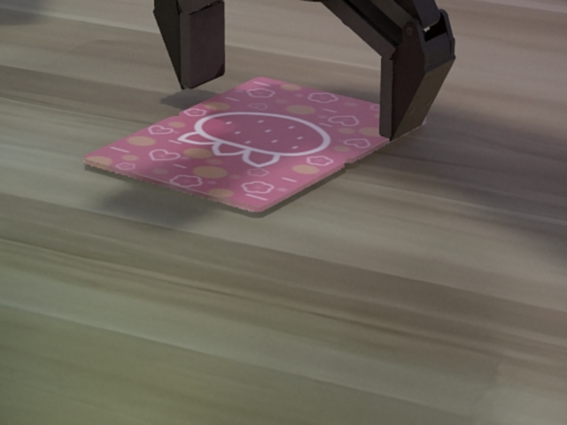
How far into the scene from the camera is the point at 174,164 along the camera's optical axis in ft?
2.842

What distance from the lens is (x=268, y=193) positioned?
0.836 meters

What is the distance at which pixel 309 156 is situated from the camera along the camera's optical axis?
2.872 feet

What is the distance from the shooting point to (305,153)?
878 mm

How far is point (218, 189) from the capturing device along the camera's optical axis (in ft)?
2.753

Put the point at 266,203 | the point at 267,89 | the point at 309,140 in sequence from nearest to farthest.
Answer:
the point at 266,203 → the point at 309,140 → the point at 267,89

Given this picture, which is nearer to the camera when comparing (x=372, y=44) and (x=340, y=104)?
(x=372, y=44)

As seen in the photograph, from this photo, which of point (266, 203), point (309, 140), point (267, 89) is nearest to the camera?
point (266, 203)

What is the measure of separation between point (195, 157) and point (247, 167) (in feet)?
0.087

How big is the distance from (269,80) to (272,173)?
0.123 metres

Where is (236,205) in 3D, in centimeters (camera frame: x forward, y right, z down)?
(82.8, -2.0, -0.3)

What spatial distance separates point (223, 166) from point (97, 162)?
0.184ft

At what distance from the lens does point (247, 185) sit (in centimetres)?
84.4

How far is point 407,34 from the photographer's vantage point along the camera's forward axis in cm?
85.4

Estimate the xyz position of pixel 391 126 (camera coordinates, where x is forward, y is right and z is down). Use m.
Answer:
(0.876, 0.048, -0.038)

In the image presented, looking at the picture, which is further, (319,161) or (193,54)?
(193,54)

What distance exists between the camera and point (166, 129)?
0.906m

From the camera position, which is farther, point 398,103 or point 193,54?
point 193,54

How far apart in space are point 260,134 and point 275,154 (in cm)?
2.6

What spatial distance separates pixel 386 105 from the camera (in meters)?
0.873

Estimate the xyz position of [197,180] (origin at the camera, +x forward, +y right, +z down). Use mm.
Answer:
(849, -37, -14)

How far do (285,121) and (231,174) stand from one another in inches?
2.77

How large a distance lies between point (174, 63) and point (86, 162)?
0.089m
